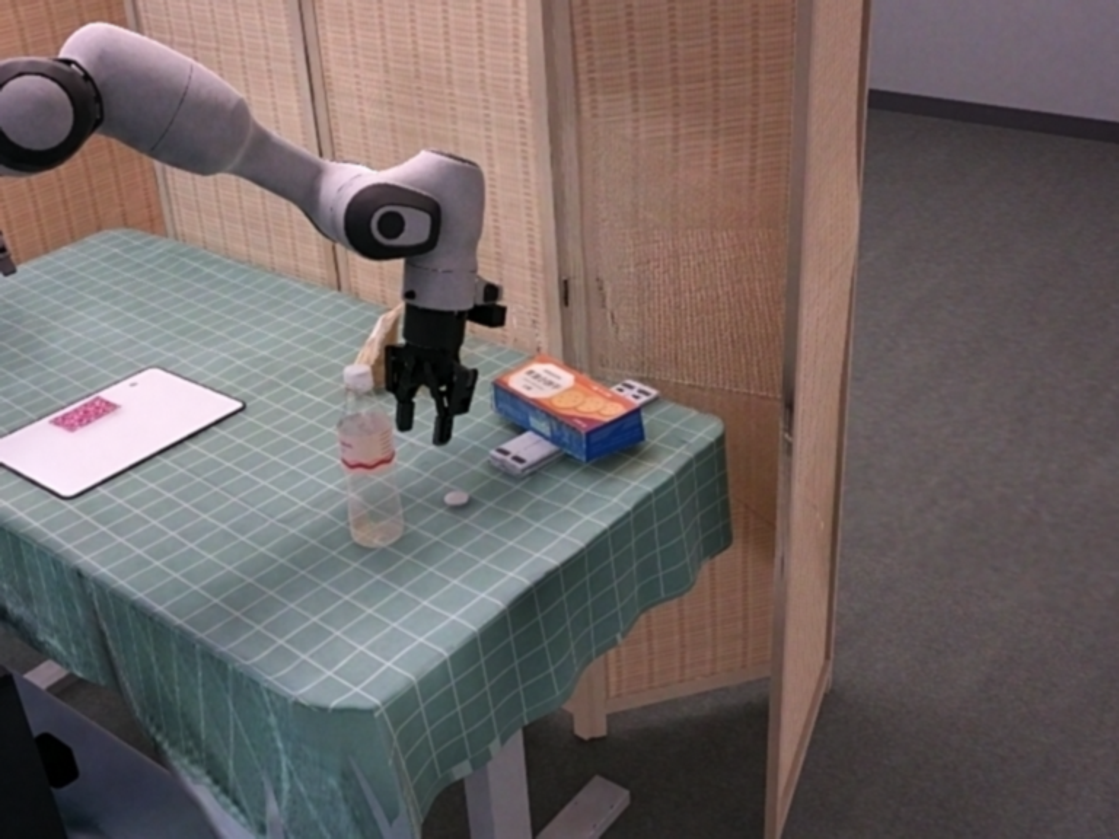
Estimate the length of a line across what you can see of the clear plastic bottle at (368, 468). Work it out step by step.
Actual span ≈ 6.2 cm
Edge pixels: (342, 472), (396, 465)
Span in pixels = sqrt((396 - 342)^2 + (472 - 465)^2) = 54 px
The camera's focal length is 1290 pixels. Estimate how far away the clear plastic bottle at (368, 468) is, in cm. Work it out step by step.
Distance = focal length * actual span / span in pixels = 1290 * 6.2 / 54 = 148.1 cm
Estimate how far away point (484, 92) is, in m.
1.80
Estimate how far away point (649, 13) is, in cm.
172.0
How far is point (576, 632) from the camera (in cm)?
154.6
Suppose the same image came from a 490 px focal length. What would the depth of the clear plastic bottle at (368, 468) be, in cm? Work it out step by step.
Distance = focal length * actual span / span in pixels = 490 * 6.2 / 54 = 56.3 cm
